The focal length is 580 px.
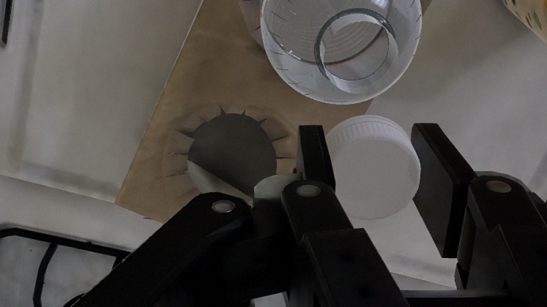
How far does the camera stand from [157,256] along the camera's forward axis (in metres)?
0.104

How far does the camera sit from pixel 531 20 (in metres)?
0.322

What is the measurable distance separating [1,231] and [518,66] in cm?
43.0

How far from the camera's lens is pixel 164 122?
327mm

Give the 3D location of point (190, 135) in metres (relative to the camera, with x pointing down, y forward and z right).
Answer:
(-0.013, 0.410, -0.059)

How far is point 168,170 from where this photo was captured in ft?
1.112

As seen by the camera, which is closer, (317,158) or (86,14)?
(317,158)

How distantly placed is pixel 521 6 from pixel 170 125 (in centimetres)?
21.3

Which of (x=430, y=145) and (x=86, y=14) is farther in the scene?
(x=86, y=14)

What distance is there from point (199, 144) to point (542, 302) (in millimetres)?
340

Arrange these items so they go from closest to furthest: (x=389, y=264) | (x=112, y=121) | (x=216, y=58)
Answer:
(x=216, y=58), (x=112, y=121), (x=389, y=264)

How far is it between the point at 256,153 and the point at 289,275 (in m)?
0.294

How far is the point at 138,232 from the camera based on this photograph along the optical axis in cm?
49.9

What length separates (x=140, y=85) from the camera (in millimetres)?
398

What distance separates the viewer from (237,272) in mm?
119

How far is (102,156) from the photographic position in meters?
0.421

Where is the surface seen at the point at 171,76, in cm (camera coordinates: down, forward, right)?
(-4.2, 31.6, -5.6)
